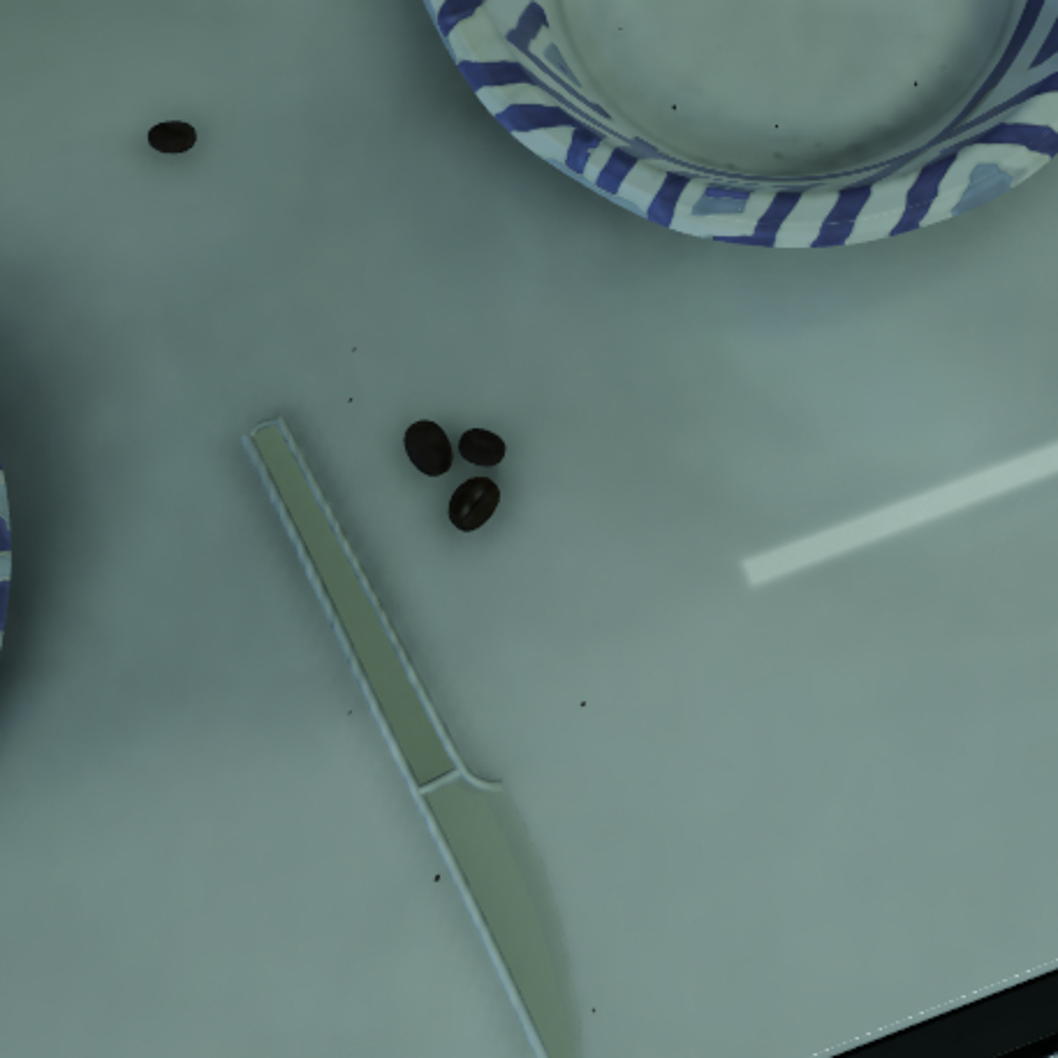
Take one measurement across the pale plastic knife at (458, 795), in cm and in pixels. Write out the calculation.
Actual size ≈ 14.0 cm
Edges: (279, 417), (580, 1051)
Size in the image = sqrt((580 - 279)^2 + (1051 - 417)^2) = 702 px
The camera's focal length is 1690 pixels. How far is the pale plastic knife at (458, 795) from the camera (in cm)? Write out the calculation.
Depth = focal length * actual size / size in the image = 1690 * 14.0 / 702 = 33.7 cm
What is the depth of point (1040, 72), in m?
0.327
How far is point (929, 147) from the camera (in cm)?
33.6
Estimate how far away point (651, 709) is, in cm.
34.0
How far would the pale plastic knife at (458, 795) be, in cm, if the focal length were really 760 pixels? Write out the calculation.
Depth = focal length * actual size / size in the image = 760 * 14.0 / 702 = 15.2 cm
